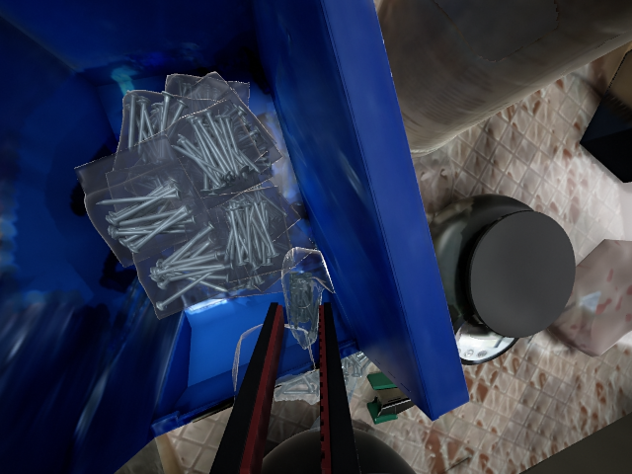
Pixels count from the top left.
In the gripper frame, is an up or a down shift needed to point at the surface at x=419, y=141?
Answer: up
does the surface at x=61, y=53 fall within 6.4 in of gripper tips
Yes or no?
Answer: no
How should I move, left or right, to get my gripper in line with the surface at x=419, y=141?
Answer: right
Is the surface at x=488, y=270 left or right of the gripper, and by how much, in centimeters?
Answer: 16 cm right
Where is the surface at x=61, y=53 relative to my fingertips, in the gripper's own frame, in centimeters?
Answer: 15 cm left, 15 cm up, 8 cm forward
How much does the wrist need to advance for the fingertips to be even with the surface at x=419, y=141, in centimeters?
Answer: ~10 cm
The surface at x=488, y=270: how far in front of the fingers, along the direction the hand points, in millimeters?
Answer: ~45 mm
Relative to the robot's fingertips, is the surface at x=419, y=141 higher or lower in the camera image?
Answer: higher
